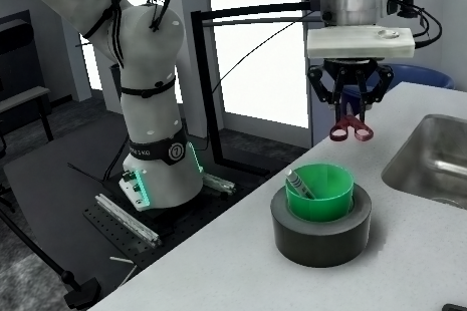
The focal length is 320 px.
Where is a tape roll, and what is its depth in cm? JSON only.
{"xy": [306, 249], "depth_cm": 33.2}
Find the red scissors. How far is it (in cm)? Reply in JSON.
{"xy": [351, 117], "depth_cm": 53.6}
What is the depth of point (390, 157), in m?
0.553
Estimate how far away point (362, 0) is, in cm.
36.9
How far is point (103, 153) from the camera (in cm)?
101.0
